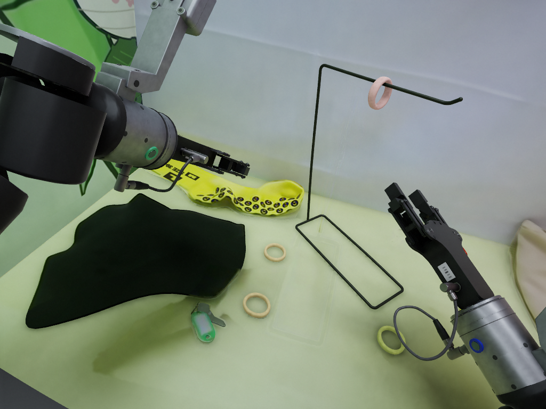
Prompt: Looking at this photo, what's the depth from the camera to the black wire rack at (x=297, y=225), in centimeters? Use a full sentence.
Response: Along the camera's viewing axis, the black wire rack at (x=297, y=225) is 63.7 centimeters out.

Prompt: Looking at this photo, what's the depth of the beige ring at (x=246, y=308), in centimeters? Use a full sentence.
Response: Along the camera's viewing axis, the beige ring at (x=246, y=308) is 48.4 centimeters out.

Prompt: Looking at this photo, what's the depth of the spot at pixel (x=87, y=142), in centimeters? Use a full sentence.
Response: Along the camera's viewing axis, the spot at pixel (x=87, y=142) is 23.2 centimeters out.

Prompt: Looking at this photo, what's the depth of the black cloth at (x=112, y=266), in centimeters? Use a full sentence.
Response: Along the camera's viewing axis, the black cloth at (x=112, y=266) is 50.0 centimeters out.

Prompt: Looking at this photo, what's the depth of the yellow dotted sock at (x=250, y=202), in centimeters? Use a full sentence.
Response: Along the camera's viewing axis, the yellow dotted sock at (x=250, y=202) is 66.7 centimeters out.

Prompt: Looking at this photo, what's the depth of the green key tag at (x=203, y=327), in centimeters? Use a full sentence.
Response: Along the camera's viewing axis, the green key tag at (x=203, y=327) is 45.7 centimeters out.

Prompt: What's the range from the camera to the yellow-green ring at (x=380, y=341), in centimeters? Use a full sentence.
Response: The range from the camera to the yellow-green ring at (x=380, y=341) is 47.1 centimeters.

